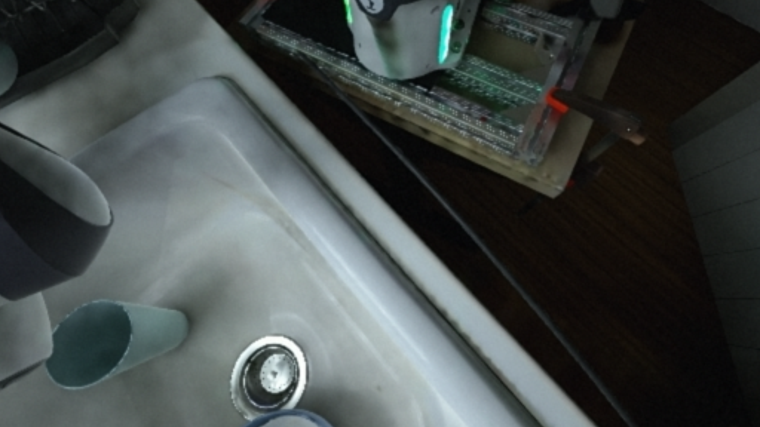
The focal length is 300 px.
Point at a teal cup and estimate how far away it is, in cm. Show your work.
Position in the image: (101, 340)
Endpoints: (96, 301), (127, 368)
Apparent size = sqrt((127 - 96)**2 + (368 - 301)**2) = 74 px
Real size ~ 8.8 cm
Distance from the camera = focal length * real size / apparent size = 300 * 8.8 / 74 = 35.7 cm
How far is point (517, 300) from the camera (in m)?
1.116
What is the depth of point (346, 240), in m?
0.303
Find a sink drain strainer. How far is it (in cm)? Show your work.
Position in the image: (272, 386)
Endpoints: (243, 377), (297, 377)
Apparent size = 297 - 243 = 54 px
Real size ~ 7.8 cm
Distance from the camera = focal length * real size / apparent size = 300 * 7.8 / 54 = 43.3 cm
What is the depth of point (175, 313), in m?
0.447
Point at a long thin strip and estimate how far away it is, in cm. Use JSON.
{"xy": [500, 266], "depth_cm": 22.1}
